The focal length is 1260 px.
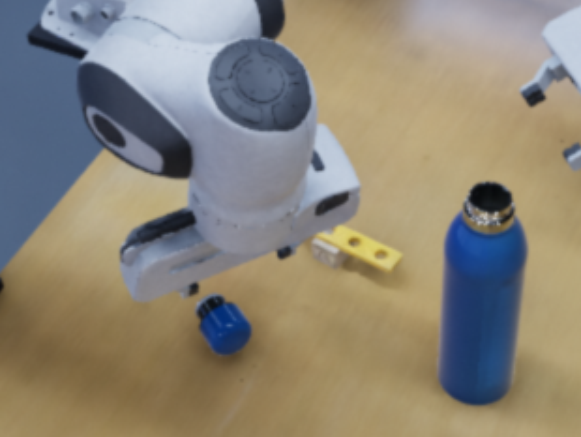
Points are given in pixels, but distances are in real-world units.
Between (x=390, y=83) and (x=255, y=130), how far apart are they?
25.16 inches

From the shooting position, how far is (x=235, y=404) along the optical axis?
1156 millimetres

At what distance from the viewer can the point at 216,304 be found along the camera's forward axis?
3.893ft

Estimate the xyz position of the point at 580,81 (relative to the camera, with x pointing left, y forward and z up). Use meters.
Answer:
(-0.268, 1.179, 0.127)

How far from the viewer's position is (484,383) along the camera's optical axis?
1115 mm

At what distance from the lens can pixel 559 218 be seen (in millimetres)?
1287

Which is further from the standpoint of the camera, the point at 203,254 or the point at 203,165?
the point at 203,254

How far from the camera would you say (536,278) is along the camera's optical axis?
4.058 feet

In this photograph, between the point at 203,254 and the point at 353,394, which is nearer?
the point at 203,254

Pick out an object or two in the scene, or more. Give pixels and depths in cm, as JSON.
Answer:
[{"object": "yellow strip", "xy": [396, 257], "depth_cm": 122.2}, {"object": "blue bottle", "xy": [476, 280], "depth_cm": 101.5}]

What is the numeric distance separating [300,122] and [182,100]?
8.1 centimetres

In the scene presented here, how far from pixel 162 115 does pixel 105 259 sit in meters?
0.449

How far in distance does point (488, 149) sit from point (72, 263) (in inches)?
17.98

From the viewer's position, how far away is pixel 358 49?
4.858 feet

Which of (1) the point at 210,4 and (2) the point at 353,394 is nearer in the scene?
(1) the point at 210,4

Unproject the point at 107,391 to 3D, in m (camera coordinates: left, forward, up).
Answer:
(0.169, 1.172, -0.159)

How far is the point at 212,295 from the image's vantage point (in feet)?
3.917

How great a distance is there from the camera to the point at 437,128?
138.4 cm
